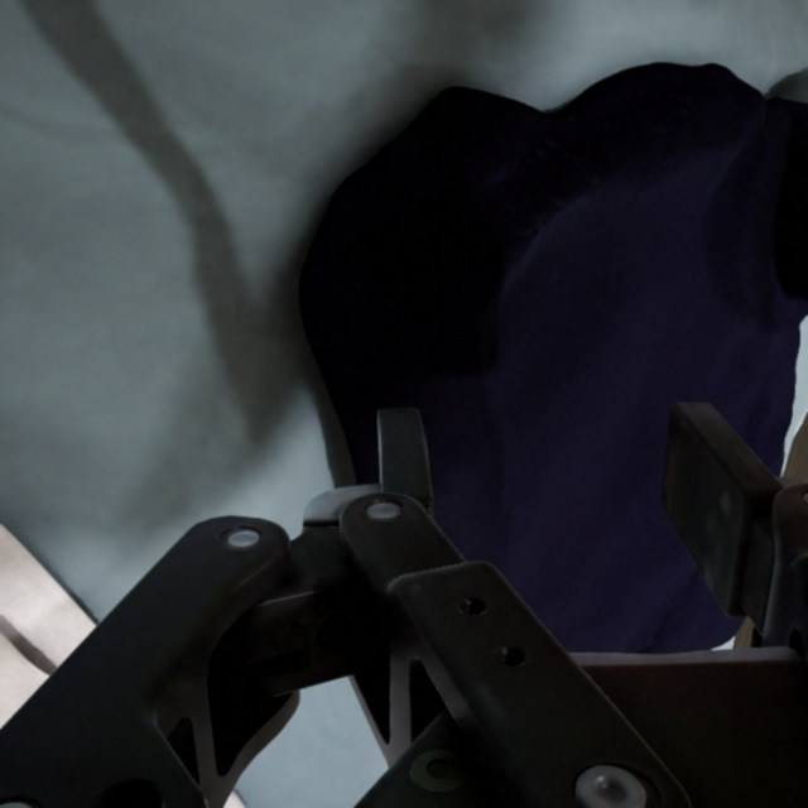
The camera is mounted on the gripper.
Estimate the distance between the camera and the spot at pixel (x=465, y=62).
That's 212 mm.
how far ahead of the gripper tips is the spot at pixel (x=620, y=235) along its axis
Approximately 72 mm.
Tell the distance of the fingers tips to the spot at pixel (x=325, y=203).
Something like 78 mm.
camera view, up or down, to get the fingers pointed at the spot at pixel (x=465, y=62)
Up from the camera's view.
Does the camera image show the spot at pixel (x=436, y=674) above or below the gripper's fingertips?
In the camera image, the spot at pixel (x=436, y=674) is below the gripper's fingertips.
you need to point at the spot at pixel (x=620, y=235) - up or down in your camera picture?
It has to go up to point at the spot at pixel (x=620, y=235).
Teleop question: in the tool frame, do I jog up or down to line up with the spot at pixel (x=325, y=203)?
In the gripper's own frame, the vertical direction toward the spot at pixel (x=325, y=203) is up.
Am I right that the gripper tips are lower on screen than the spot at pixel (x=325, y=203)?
Yes.
